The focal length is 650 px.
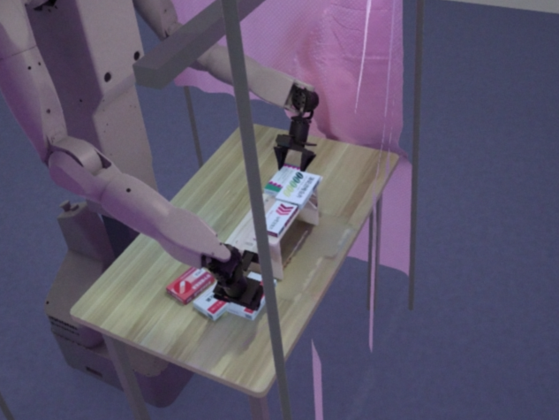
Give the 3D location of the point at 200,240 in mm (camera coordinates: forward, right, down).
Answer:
(1449, -178, 67)

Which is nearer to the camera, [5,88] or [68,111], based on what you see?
[5,88]

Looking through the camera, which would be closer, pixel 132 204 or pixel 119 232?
pixel 132 204

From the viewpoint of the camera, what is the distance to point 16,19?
141.2 cm

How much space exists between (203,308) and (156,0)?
0.88 m

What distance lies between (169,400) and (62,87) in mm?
1163

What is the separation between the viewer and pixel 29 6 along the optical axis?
1498 mm

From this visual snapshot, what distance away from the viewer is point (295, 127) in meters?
1.88

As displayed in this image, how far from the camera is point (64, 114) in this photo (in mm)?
1757

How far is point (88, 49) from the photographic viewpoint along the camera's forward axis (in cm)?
155.2

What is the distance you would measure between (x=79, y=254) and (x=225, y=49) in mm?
914

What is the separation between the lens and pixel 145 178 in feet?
6.50

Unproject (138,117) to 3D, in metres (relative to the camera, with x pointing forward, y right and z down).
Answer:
(1.872, -0.408, -0.268)

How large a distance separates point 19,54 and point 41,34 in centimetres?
20.0

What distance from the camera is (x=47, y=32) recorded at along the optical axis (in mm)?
1585

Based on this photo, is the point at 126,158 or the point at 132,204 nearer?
the point at 132,204

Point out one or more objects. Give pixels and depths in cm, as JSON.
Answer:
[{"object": "red pill box", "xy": [199, 280], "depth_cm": 176.6}]

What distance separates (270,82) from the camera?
1882 millimetres
